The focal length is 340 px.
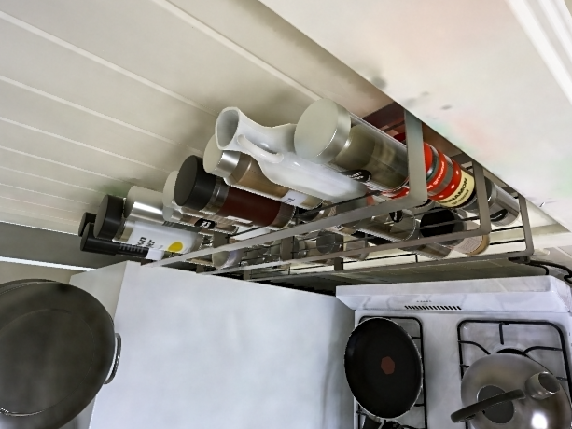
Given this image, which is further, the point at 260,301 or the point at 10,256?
the point at 10,256

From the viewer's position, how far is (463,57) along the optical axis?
210 mm

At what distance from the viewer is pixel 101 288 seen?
36.58 inches

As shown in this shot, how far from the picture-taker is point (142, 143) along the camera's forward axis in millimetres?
391

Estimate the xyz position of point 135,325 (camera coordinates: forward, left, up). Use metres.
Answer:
(0.802, 0.347, -0.255)

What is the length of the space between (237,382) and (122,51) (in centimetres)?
89.5

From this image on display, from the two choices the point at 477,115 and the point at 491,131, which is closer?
the point at 477,115

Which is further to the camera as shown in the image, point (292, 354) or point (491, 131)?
point (292, 354)

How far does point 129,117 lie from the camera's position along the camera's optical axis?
1.123 feet

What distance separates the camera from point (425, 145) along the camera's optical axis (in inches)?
11.74

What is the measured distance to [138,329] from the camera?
2.639ft

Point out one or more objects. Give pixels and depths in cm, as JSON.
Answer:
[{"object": "black pan", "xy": [394, 389], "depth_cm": 98.1}, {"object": "herb jar", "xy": [340, 151], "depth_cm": 23.1}, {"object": "silver kettle", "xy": [495, 380], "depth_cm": 69.2}]

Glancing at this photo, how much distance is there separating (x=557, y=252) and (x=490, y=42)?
77.3 centimetres

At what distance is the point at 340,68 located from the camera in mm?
259

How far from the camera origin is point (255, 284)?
1.03 m

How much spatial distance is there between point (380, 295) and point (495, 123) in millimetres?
808

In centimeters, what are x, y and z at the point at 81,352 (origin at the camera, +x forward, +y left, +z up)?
(57.0, 33.4, -22.7)

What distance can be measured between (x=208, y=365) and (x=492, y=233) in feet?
2.40
